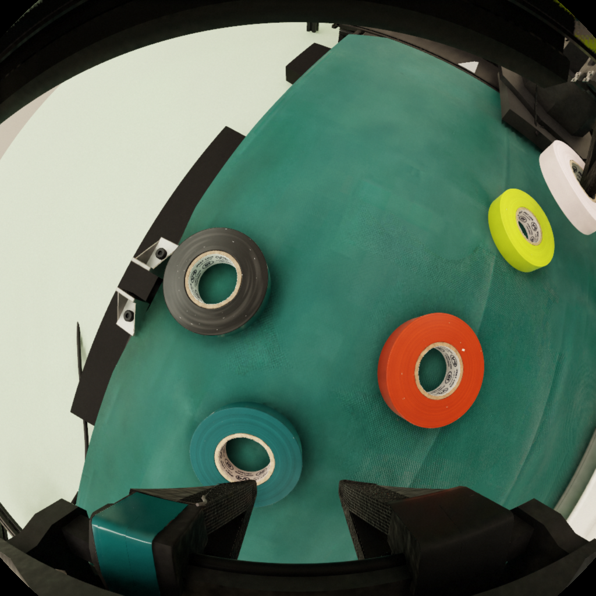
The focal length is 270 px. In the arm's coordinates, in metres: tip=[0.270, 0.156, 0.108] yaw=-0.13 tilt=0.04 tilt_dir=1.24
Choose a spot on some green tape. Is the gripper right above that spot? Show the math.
Green tape: at (205, 440)
Where the gripper would land: (297, 468)
Error right in the picture ≈ -0.056 m
Error up in the picture ≈ 0.016 m
Picture right, in the arm's axes = (cos(yaw), sin(yaw)) = (cos(-0.13), sin(-0.13)) = (0.992, -0.130)
Picture up, in the arm's axes = (-sin(yaw), cos(yaw)) = (0.130, 0.992)
Move = error right × picture right + error up × picture up = -0.056 × (0.992, -0.130) + 0.016 × (0.130, 0.992) = (-0.053, 0.023) m
New position = tip + move = (0.270, 0.156) + (-0.053, 0.023) = (0.217, 0.179) m
Length of the move = √((-0.053)² + 0.023²) = 0.058 m
Lined up (within 0.02 m)? 0.058 ≥ 0.02, so no
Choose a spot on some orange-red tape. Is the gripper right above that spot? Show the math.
Orange-red tape: at (424, 334)
Where the gripper would land: (297, 468)
Error right in the picture ≈ 0.079 m
Error up in the picture ≈ 0.081 m
Picture right, in the arm's axes = (cos(yaw), sin(yaw)) = (cos(-0.13), sin(-0.13)) = (0.992, -0.130)
Picture up, in the arm's axes = (-sin(yaw), cos(yaw)) = (0.130, 0.992)
Move = error right × picture right + error up × picture up = 0.079 × (0.992, -0.130) + 0.081 × (0.130, 0.992) = (0.089, 0.070) m
New position = tip + move = (0.270, 0.156) + (0.089, 0.070) = (0.359, 0.226) m
Length of the move = √(0.089² + 0.070²) = 0.113 m
Lined up (within 0.02 m)? 0.113 ≥ 0.02, so no
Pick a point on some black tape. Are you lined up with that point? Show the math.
Black tape: at (252, 305)
Where the gripper would land: (297, 468)
Error right in the picture ≈ -0.026 m
Error up in the picture ≈ 0.099 m
Picture right, in the arm's axes = (cos(yaw), sin(yaw)) = (cos(-0.13), sin(-0.13)) = (0.992, -0.130)
Picture up, in the arm's axes = (-sin(yaw), cos(yaw)) = (0.130, 0.992)
Move = error right × picture right + error up × picture up = -0.026 × (0.992, -0.130) + 0.099 × (0.130, 0.992) = (-0.013, 0.102) m
New position = tip + move = (0.270, 0.156) + (-0.013, 0.102) = (0.257, 0.258) m
Length of the move = √((-0.013)² + 0.102²) = 0.103 m
Lined up (within 0.02 m)? 0.103 ≥ 0.02, so no
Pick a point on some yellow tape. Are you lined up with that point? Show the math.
Yellow tape: at (529, 251)
Where the gripper would land: (297, 468)
Error right in the picture ≈ 0.195 m
Error up in the picture ≈ 0.143 m
Picture right, in the arm's axes = (cos(yaw), sin(yaw)) = (cos(-0.13), sin(-0.13)) = (0.992, -0.130)
Picture up, in the arm's axes = (-sin(yaw), cos(yaw)) = (0.130, 0.992)
Move = error right × picture right + error up × picture up = 0.195 × (0.992, -0.130) + 0.143 × (0.130, 0.992) = (0.212, 0.117) m
New position = tip + move = (0.270, 0.156) + (0.212, 0.117) = (0.482, 0.273) m
Length of the move = √(0.212² + 0.117²) = 0.242 m
Lined up (within 0.02 m)? 0.242 ≥ 0.02, so no
